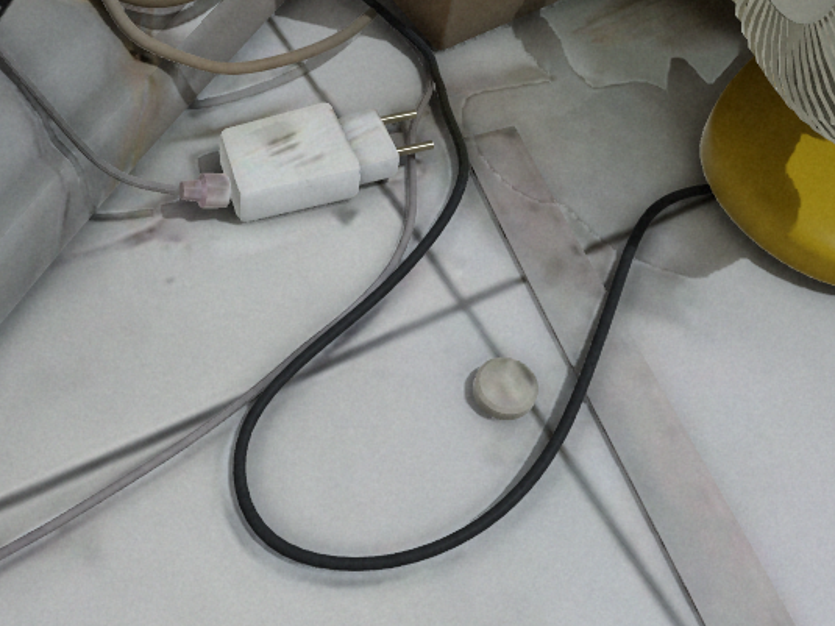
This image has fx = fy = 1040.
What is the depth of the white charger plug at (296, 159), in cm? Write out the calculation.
True span ≈ 8.9 cm
Edge pixels: (179, 186), (390, 138)
Span in the image = √((390 - 179)² + (186 - 138)²) = 216 px
Distance from the camera = focal length · true span / span in the image = 1040 · 8.9 / 216 = 42.9 cm
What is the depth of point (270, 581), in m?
0.344
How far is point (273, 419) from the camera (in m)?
0.376
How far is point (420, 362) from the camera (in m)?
0.395
